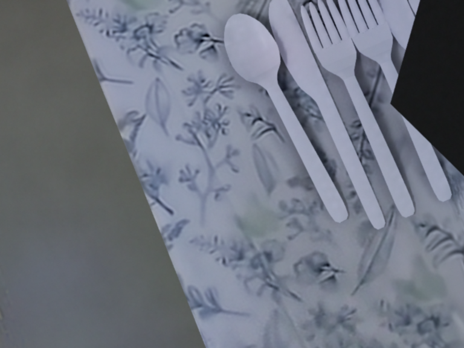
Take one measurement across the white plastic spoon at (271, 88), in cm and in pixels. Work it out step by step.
Real span ≈ 15.4 cm
Edges: (234, 14), (338, 222)
Span in the image = √((338 − 234)² + (222 − 14)²) = 233 px
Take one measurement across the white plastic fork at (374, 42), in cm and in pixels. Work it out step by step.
Real span ≈ 2.4 cm
Edges: (358, 49), (392, 36)
Span in the image = √((392 − 358)² + (49 − 36)²) = 36 px
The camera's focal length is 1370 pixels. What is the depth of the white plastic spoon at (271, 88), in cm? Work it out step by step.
Depth = focal length × real span / span in the image = 1370 × 15.4 / 233 = 90.5 cm
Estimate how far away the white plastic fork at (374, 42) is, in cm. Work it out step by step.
Depth = focal length × real span / span in the image = 1370 × 2.4 / 36 = 91.3 cm
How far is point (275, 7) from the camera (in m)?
0.909
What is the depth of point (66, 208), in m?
1.670
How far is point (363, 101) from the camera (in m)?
0.886
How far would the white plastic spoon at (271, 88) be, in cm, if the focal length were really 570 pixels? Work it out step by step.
Depth = focal length × real span / span in the image = 570 × 15.4 / 233 = 37.7 cm
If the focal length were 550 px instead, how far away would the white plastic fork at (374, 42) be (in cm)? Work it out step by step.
Depth = focal length × real span / span in the image = 550 × 2.4 / 36 = 36.7 cm
